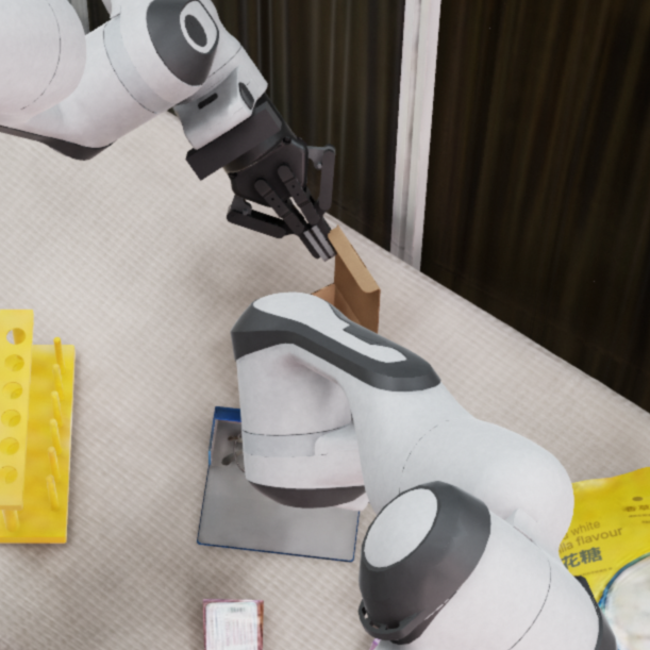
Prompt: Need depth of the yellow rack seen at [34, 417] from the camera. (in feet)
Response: 8 feet

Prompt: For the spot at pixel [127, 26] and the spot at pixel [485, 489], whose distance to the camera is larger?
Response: The spot at pixel [127, 26]

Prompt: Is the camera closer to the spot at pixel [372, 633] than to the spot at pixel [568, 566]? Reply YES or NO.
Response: YES

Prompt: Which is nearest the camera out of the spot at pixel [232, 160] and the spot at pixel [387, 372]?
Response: The spot at pixel [387, 372]

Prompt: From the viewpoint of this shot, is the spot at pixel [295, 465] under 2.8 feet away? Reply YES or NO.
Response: NO

